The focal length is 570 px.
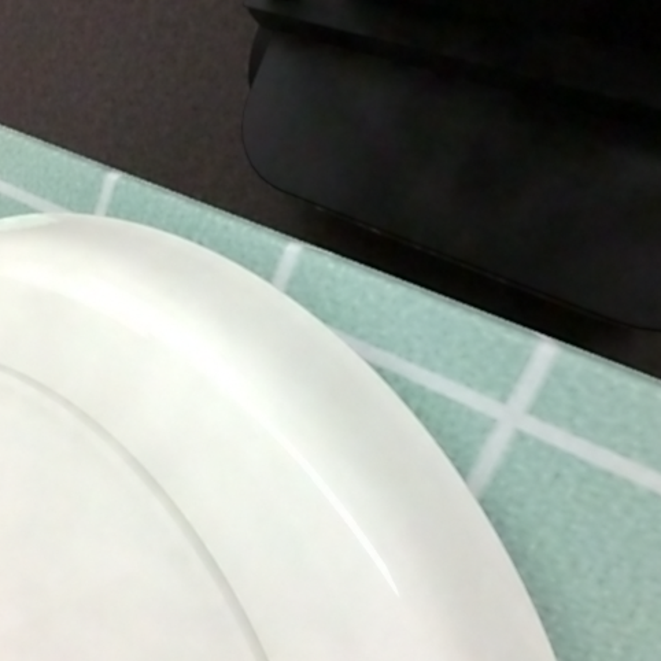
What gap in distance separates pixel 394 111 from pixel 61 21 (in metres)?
0.730

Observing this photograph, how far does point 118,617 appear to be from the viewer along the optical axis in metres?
0.070

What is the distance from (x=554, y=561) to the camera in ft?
0.351

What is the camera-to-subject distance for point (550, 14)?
1.763 ft

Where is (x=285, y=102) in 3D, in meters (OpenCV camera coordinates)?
(-0.063, -0.271, 0.684)

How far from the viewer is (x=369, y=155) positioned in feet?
2.185

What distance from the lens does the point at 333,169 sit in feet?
2.216

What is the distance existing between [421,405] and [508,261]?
1.832 feet

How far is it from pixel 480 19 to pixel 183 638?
0.627 meters

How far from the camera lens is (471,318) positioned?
10.8 centimetres

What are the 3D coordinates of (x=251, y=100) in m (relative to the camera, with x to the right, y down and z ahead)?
(-0.105, -0.281, 0.693)

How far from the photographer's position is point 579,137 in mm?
622

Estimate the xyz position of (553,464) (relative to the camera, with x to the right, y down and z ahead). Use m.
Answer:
(0.034, 0.022, 0.106)

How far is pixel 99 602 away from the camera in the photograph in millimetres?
70

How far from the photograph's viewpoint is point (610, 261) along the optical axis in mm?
622

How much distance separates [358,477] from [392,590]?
12mm
